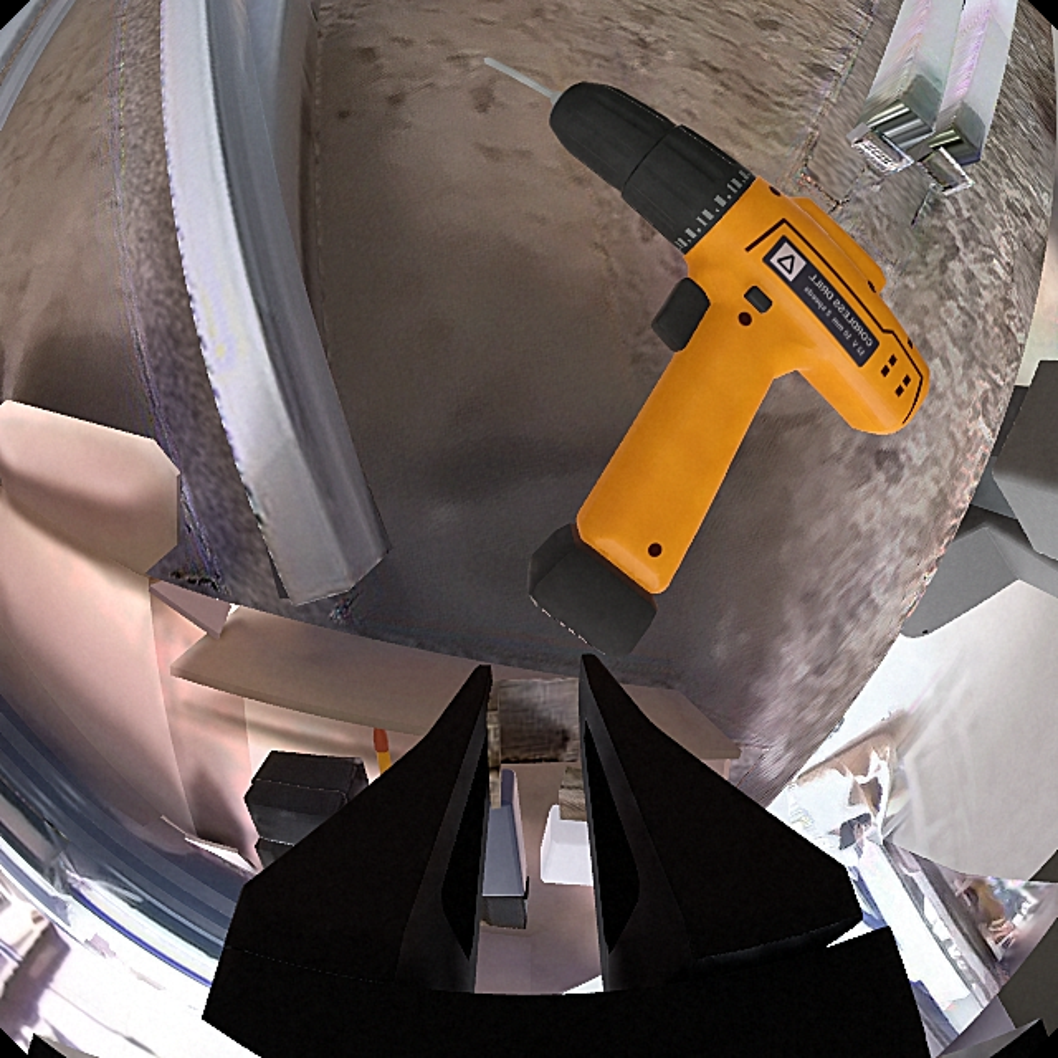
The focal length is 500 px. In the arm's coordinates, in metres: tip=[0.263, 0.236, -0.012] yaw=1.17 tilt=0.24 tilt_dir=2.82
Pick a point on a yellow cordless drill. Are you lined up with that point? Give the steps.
Yellow cordless drill: pixel (744, 313)
Where the gripper would land: (538, 570)
Offset right in the picture ~ 0.075 m
Offset up in the picture ~ 0.096 m
Picture right, in the arm's axes = (cos(yaw), sin(yaw)) = (cos(1.17), sin(1.17)) = (0.390, 0.921)
Picture up, in the arm's axes = (-sin(yaw), cos(yaw)) = (-0.921, 0.390)
Move = offset right * picture right + offset up * picture up = 0.075 * (0.390, 0.921) + 0.096 * (-0.921, 0.390) = (-0.059, 0.107) m
Target = tip + move = (0.263, 0.236) + (-0.059, 0.107) = (0.204, 0.343) m
Distance to move = sqrt((-0.059)**2 + 0.107**2) = 0.122 m
Lined up (within 0.02 m)? 0.122 >= 0.02, so no
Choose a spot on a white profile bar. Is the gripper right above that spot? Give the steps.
White profile bar: pixel (875, 136)
Where the gripper would land: (538, 570)
Offset right in the picture ~ 0.154 m
Offset up in the picture ~ 0.196 m
Picture right, in the arm's axes = (cos(yaw), sin(yaw)) = (cos(1.17), sin(1.17)) = (0.390, 0.921)
Picture up, in the arm's axes = (-sin(yaw), cos(yaw)) = (-0.921, 0.390)
Move = offset right * picture right + offset up * picture up = 0.154 * (0.390, 0.921) + 0.196 * (-0.921, 0.390) = (-0.120, 0.218) m
Target = tip + move = (0.263, 0.236) + (-0.120, 0.218) = (0.143, 0.454) m
Distance to move = sqrt((-0.120)**2 + 0.218**2) = 0.249 m
Lined up (within 0.02 m)? 0.249 >= 0.02, so no
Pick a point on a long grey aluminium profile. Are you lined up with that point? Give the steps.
Long grey aluminium profile: pixel (230, 301)
Where the gripper would land: (538, 570)
Offset right in the picture ~ -0.088 m
Offset up in the picture ~ 0.097 m
Picture right, in the arm's axes = (cos(yaw), sin(yaw)) = (cos(1.17), sin(1.17)) = (0.390, 0.921)
Picture up, in the arm's axes = (-sin(yaw), cos(yaw)) = (-0.921, 0.390)
Move = offset right * picture right + offset up * picture up = -0.088 * (0.390, 0.921) + 0.097 * (-0.921, 0.390) = (-0.124, -0.043) m
Target = tip + move = (0.263, 0.236) + (-0.124, -0.043) = (0.139, 0.193) m
Distance to move = sqrt((-0.124)**2 + (-0.043)**2) = 0.131 m
Lined up (within 0.02 m)? 0.131 >= 0.02, so no
